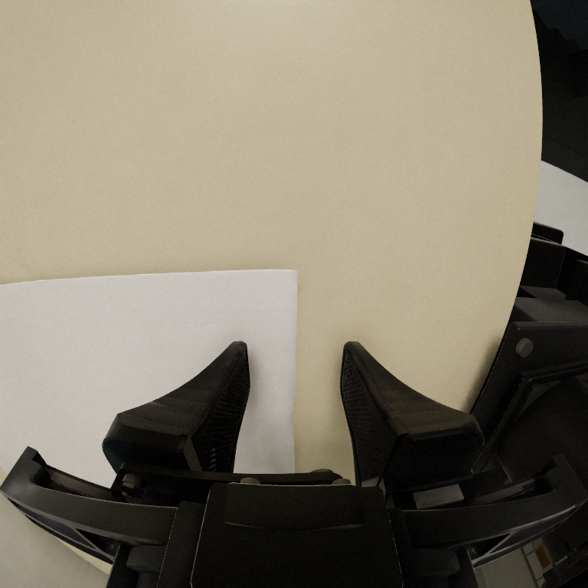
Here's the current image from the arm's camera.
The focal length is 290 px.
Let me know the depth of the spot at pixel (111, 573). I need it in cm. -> 2.6 centimetres.
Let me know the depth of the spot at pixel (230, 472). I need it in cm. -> 8.6 centimetres.
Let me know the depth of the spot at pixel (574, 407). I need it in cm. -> 9.1 centimetres.
